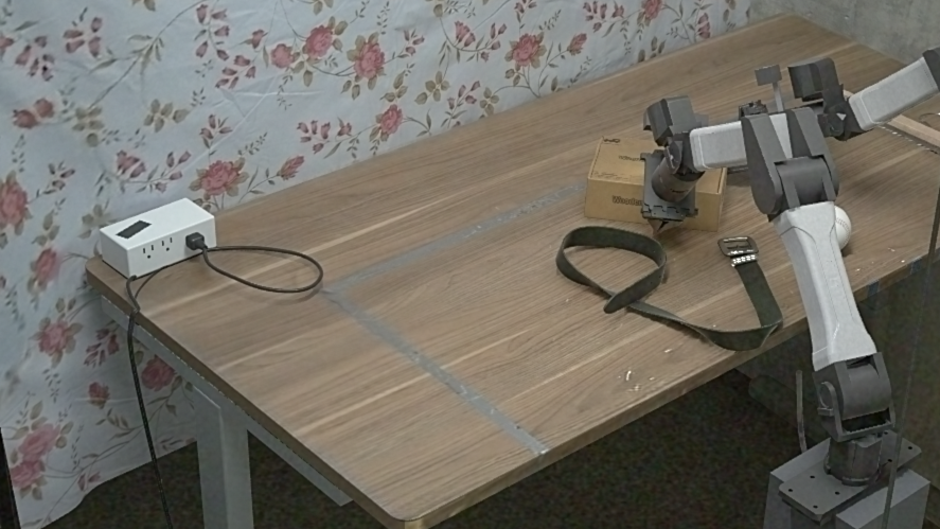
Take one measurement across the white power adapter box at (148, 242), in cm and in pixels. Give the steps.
Physical size ~ 16.1 cm
Edge pixels: (101, 260), (214, 219)
Size in pixels = sqrt((214 - 101)**2 + (260 - 219)**2) = 120 px
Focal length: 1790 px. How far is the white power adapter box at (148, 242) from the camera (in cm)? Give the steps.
Distance = focal length * physical size / size in pixels = 1790 * 16.1 / 120 = 240.2 cm
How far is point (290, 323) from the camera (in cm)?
239.2
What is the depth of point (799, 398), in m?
2.87
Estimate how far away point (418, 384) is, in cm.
229.7
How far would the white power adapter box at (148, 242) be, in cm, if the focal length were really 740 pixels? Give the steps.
Distance = focal length * physical size / size in pixels = 740 * 16.1 / 120 = 99.3 cm
